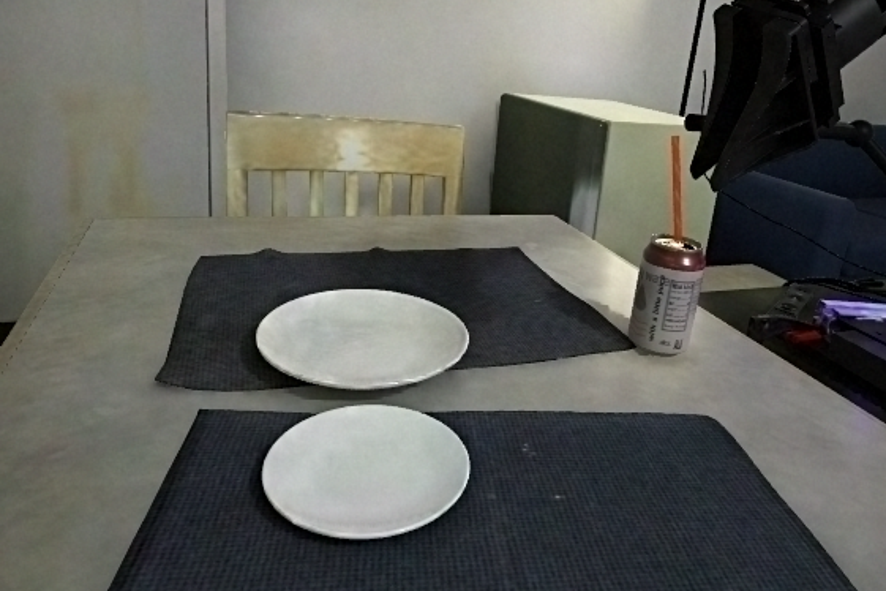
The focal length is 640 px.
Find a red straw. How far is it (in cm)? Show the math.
Location: (675, 198)
Edges: (675, 136), (678, 243)
Span in the image = sqrt((678 - 675)^2 + (243 - 136)^2) = 107 px
True span ≈ 11.3 cm
Depth = focal length * true span / span in the image = 640 * 11.3 / 107 = 67.6 cm
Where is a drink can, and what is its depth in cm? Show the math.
Location: (664, 286)
Edges: (654, 355), (677, 242)
Span in the image = sqrt((677 - 654)^2 + (355 - 242)^2) = 115 px
True span ≈ 12.2 cm
Depth = focal length * true span / span in the image = 640 * 12.2 / 115 = 67.9 cm
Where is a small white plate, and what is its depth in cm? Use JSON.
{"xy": [382, 444], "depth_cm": 47.6}
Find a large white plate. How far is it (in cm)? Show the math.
Location: (395, 348)
Edges: (255, 339), (469, 339)
Span in the image = 469 - 255 = 214 px
True span ≈ 19.4 cm
Depth = focal length * true span / span in the image = 640 * 19.4 / 214 = 58.0 cm
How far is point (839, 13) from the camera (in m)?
0.428
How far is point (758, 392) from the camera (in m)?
0.632
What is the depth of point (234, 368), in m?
0.563
